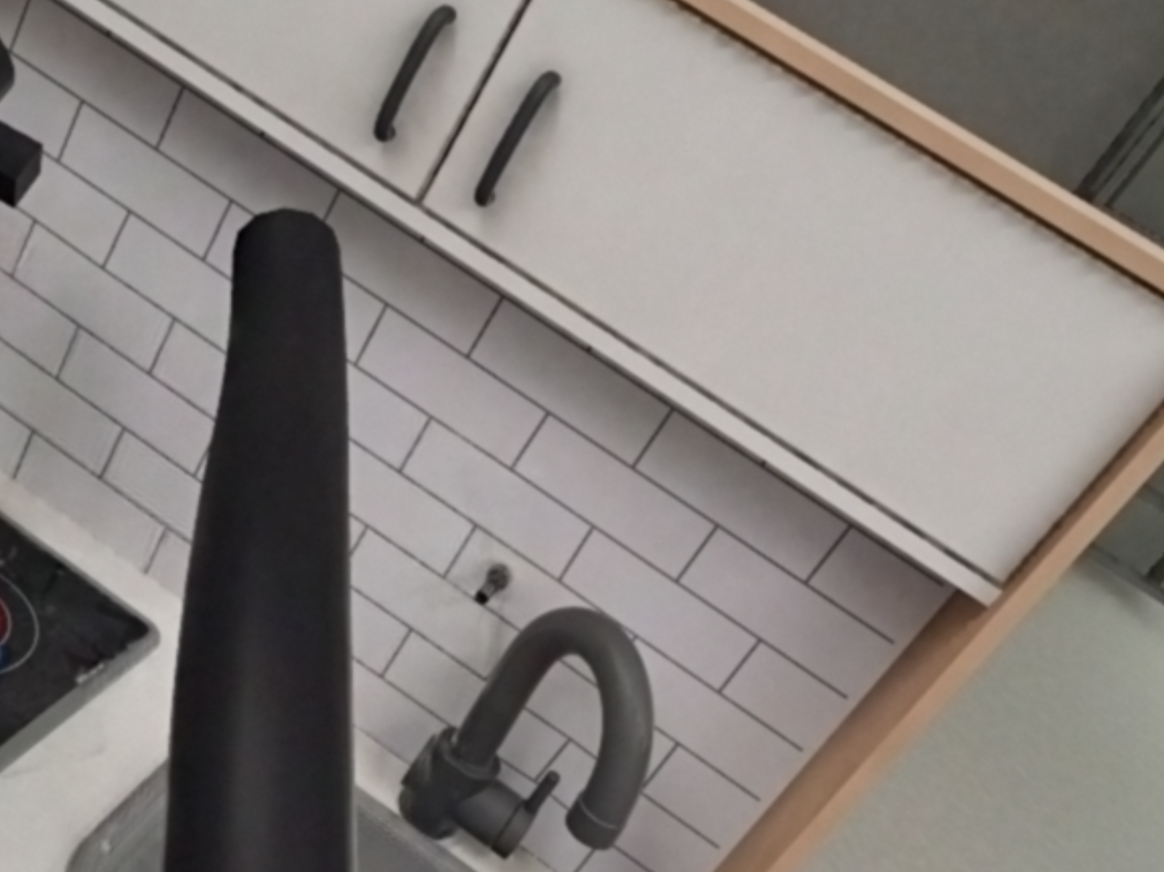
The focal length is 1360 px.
Edge to edge, how wide is the cupboard door at pixel 631,96 in m? Roughly is fine.
0.13
Give an estimate of the overall length of the cupboard door at pixel 631,96. Measure in m. Roughly is fine.
0.29
